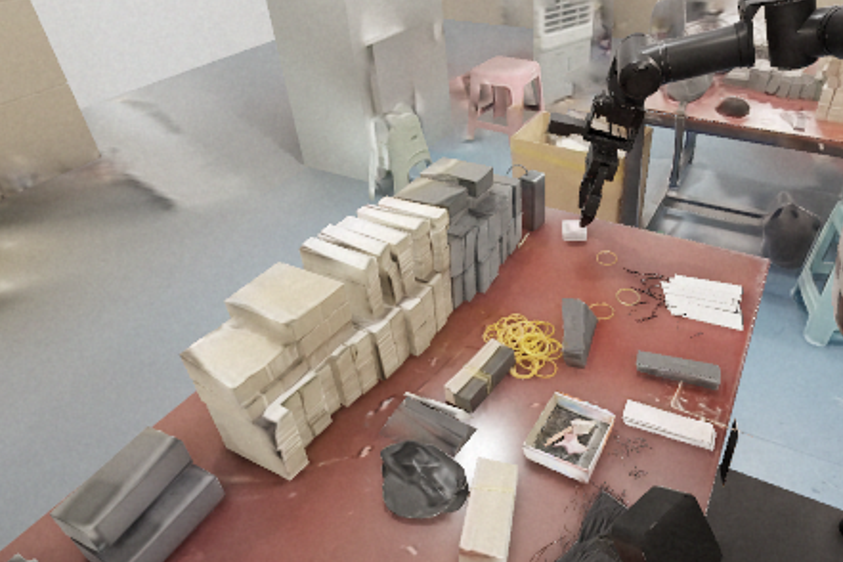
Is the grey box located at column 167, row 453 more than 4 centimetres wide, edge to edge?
Yep.
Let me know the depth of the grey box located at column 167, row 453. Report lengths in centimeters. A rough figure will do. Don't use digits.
Seventy-six centimetres.
